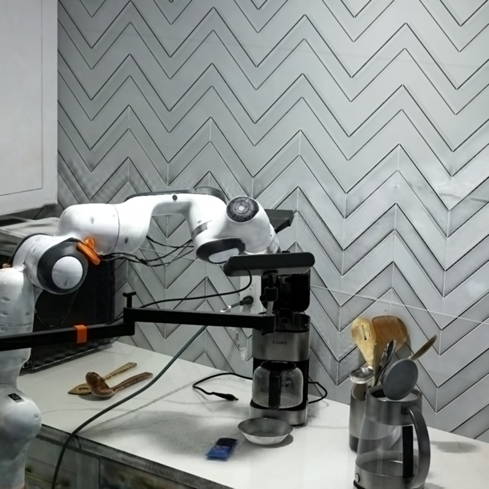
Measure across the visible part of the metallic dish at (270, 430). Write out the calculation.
Actual span ≈ 12.4 cm
Edge pixels: (240, 431), (292, 431)
Span in the image = 292 − 240 = 52 px
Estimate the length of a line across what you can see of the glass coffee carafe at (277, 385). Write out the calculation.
Actual span ≈ 12.4 cm
Edge pixels: (252, 384), (302, 386)
Span in the image = √((302 − 252)² + (386 − 384)²) = 50 px
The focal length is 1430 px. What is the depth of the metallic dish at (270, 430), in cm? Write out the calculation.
Distance from the camera = focal length × actual span / span in the image = 1430 × 12.4 / 52 = 341.0 cm
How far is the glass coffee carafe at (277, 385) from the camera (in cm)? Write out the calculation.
Distance from the camera = focal length × actual span / span in the image = 1430 × 12.4 / 50 = 354.6 cm
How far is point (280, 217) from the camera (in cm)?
329.4
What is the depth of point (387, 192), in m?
3.520
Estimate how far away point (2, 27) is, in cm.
398.1
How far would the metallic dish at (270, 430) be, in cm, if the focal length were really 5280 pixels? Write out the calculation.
Distance from the camera = focal length × actual span / span in the image = 5280 × 12.4 / 52 = 1259.1 cm
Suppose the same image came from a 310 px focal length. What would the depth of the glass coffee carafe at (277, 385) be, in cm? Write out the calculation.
Distance from the camera = focal length × actual span / span in the image = 310 × 12.4 / 50 = 76.9 cm
